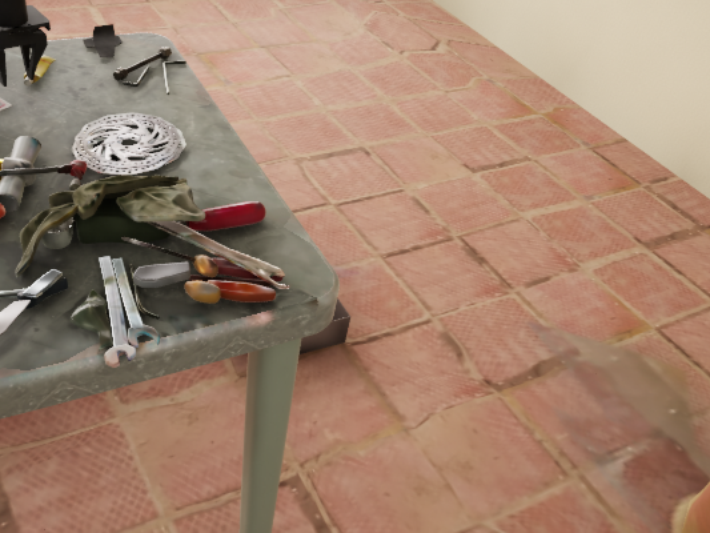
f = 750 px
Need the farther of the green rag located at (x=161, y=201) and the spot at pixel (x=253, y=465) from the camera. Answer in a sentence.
Between the green rag located at (x=161, y=201) and the spot at pixel (x=253, y=465), the object deeper in the scene is the spot at pixel (x=253, y=465).

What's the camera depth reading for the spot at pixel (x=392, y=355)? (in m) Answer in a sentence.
Along the camera's viewing axis, the spot at pixel (x=392, y=355) is 1.85 m out.

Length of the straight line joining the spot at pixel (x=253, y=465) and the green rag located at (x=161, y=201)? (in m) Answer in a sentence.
Measured in 3D, the distance from the spot at pixel (x=253, y=465) to the green rag located at (x=161, y=201) is 0.47 m.

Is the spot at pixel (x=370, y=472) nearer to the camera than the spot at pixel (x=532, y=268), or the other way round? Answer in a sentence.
From the camera's viewpoint, the closer of the spot at pixel (x=532, y=268) and the spot at pixel (x=370, y=472) is the spot at pixel (x=370, y=472).

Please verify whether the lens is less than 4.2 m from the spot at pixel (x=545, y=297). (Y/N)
Y

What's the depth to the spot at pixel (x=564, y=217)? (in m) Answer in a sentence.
From where the picture was taken, the spot at pixel (x=564, y=217) is about 2.45 m away.

